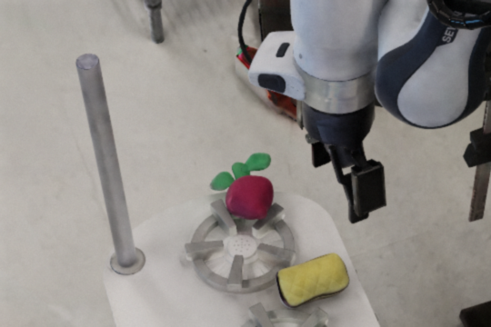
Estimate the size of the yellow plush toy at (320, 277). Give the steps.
True size ~ 8.7 cm
Endpoints: (278, 292), (346, 269)
Size in pixels = sqrt((346 - 278)**2 + (292 - 269)**2) = 72 px
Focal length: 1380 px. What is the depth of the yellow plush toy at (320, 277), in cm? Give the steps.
Distance = focal length * true size / size in pixels = 1380 * 8.7 / 72 = 166.7 cm
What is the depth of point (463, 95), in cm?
122.9
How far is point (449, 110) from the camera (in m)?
1.236
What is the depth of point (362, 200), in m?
1.424
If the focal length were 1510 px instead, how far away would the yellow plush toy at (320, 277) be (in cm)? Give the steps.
Distance = focal length * true size / size in pixels = 1510 * 8.7 / 72 = 182.5 cm
